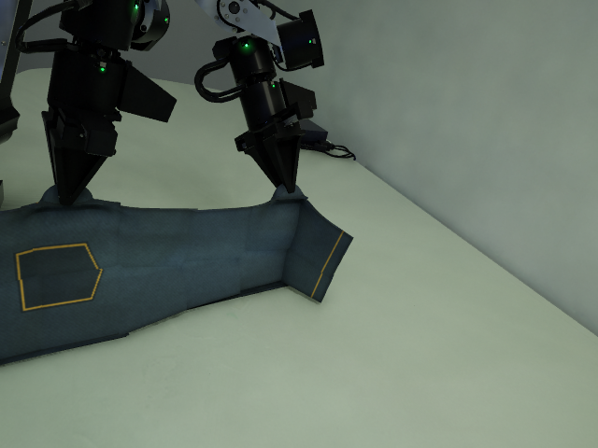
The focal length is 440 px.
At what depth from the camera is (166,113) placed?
427mm

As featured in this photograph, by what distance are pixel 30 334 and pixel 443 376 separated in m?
0.480

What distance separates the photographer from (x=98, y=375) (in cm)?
44.7

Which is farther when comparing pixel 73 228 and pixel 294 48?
pixel 294 48

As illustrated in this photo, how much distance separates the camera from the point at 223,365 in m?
0.497

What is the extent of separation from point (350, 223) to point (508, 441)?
0.525 m

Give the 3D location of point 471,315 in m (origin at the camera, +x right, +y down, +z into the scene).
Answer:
(0.280, 0.148, 0.712)

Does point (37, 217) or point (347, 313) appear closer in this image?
point (37, 217)

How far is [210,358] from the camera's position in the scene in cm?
50.1

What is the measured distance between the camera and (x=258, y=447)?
414 mm

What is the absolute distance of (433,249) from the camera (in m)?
0.909

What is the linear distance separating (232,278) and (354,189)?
0.615 metres

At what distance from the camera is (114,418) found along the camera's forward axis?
1.338 ft

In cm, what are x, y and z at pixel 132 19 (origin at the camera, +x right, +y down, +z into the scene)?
(-14.2, -17.5, 37.4)

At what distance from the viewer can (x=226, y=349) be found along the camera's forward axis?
520mm

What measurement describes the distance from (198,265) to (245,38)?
297 millimetres

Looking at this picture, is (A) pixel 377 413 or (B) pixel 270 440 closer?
(B) pixel 270 440
